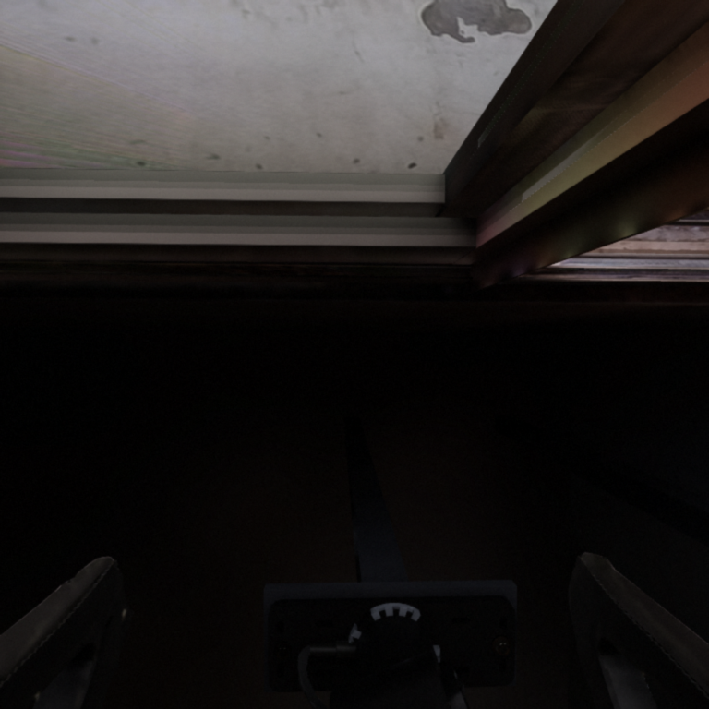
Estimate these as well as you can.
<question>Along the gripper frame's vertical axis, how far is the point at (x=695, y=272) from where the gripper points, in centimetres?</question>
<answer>You'd move 2.3 centimetres down.</answer>
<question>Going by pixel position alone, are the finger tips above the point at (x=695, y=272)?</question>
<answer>No.</answer>
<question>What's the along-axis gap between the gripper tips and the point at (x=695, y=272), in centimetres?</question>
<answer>26.6 centimetres.</answer>
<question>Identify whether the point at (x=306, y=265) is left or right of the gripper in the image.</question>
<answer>It's left for the point at (x=306, y=265).</answer>
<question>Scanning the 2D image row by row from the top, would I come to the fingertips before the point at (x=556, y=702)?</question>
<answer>Yes.</answer>
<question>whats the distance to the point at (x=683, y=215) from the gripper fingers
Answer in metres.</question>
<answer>0.132 metres away.</answer>
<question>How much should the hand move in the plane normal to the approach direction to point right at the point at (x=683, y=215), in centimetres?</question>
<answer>Shift 9.5 centimetres right and 5.8 centimetres up.</answer>
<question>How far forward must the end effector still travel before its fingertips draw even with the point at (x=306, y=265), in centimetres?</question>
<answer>The point at (x=306, y=265): 25.5 centimetres.</answer>
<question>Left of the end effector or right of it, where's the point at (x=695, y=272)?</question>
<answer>Right, judging by the image.</answer>
